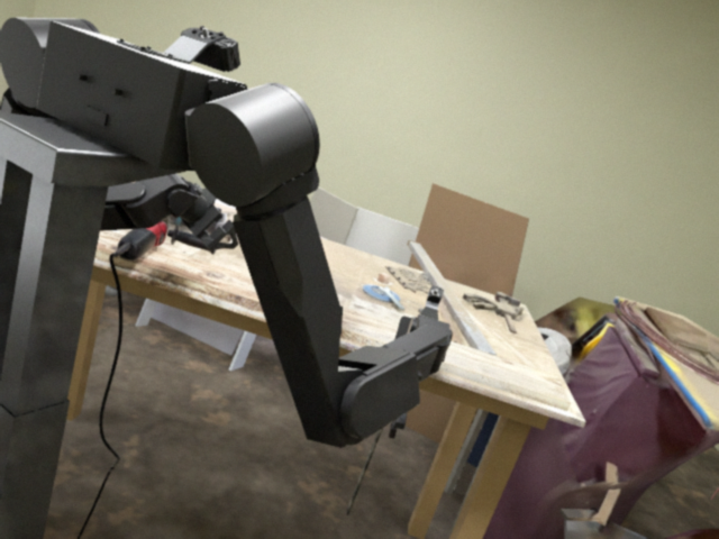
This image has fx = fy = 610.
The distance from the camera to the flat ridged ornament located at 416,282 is 1.91 m.
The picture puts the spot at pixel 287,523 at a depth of 2.09 m.
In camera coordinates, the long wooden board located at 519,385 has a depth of 1.33 m.
